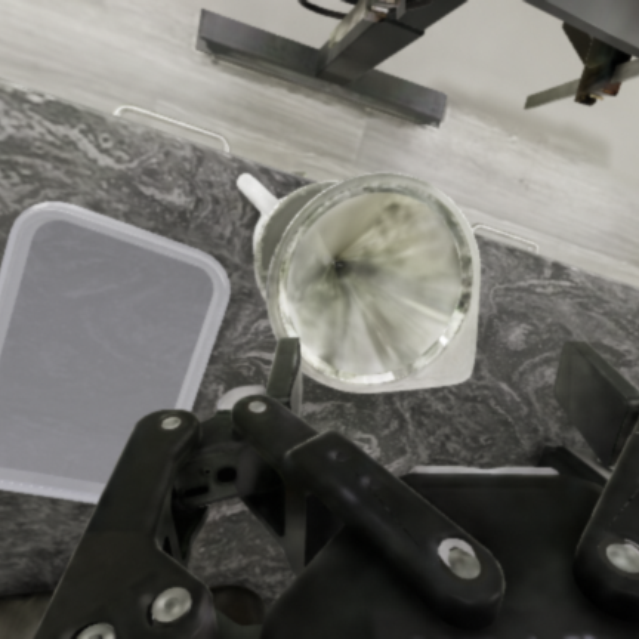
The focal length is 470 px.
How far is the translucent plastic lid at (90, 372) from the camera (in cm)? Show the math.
True size: about 22.2 cm
Opposite edges: (57, 498), (130, 225)
Size in pixels = sqrt((130 - 57)^2 + (498 - 225)^2) = 283 px
Depth = focal length * true size / size in pixels = 470 * 22.2 / 283 = 36.9 cm
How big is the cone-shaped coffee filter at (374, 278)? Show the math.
True size: about 11.0 cm
Opposite edges: (374, 171), (374, 393)
Size in pixels = 393 - 171 = 222 px
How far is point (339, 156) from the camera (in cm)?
123.8
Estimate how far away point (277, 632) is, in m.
0.066
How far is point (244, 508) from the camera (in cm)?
44.2
